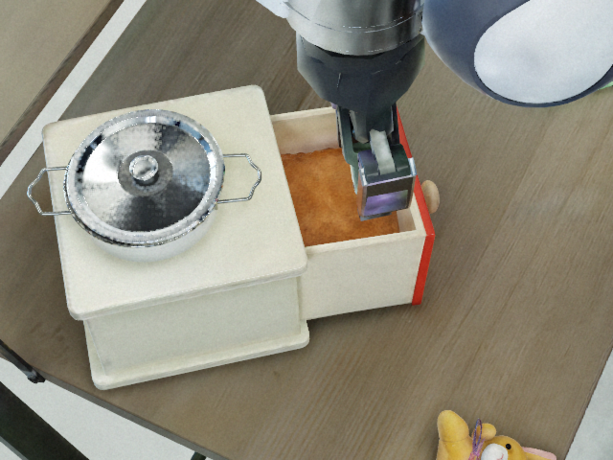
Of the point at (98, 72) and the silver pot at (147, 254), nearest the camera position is the silver pot at (147, 254).
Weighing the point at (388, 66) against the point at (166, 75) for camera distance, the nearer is the point at (388, 66).
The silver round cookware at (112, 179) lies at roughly 0.83 m from the camera.
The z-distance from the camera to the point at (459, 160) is 1.00 m.
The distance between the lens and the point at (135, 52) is 1.07 m.
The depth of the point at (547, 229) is 0.97 m.
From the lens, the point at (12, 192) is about 1.00 m away.
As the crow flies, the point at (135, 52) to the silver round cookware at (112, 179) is 0.26 m.
